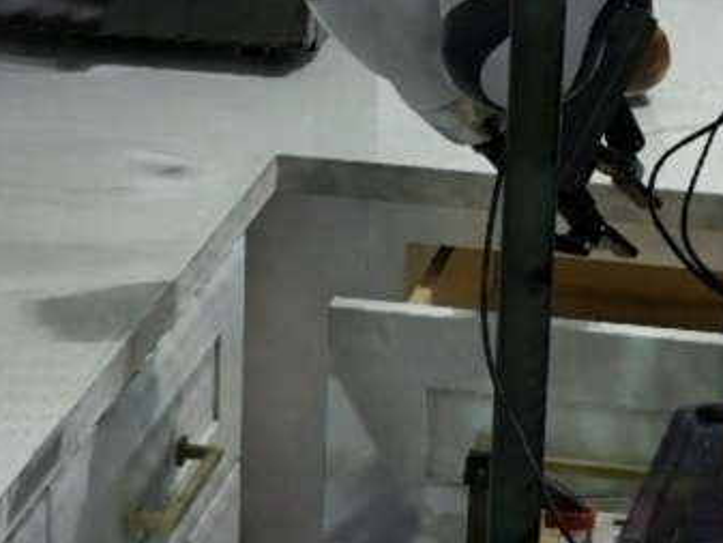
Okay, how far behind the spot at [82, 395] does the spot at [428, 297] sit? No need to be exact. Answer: 0.5 m.
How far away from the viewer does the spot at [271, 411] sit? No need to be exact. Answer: 2.7 m.
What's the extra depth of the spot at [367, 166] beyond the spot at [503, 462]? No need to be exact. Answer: 0.6 m.
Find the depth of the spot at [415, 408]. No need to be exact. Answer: 2.4 m.
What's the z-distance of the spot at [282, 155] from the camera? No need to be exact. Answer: 2.6 m.
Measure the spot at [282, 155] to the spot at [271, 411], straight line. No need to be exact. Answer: 0.2 m.
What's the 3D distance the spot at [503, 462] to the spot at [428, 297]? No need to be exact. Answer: 0.6 m.
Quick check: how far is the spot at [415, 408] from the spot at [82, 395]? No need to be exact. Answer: 0.4 m.
